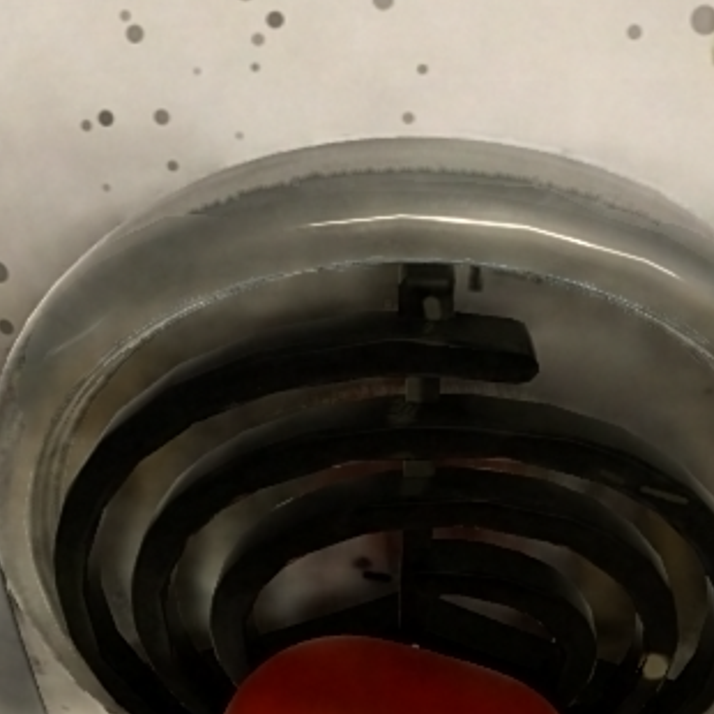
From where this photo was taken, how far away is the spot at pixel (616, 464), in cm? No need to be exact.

About 9 cm.

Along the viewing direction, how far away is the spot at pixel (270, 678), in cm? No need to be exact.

About 10 cm.

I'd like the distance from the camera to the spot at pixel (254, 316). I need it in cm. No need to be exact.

About 10 cm.

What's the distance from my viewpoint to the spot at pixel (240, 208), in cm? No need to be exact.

About 9 cm.

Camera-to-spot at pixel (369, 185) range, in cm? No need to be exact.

About 8 cm.

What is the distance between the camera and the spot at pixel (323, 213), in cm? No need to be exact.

About 9 cm.

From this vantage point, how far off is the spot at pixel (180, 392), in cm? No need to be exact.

About 9 cm.

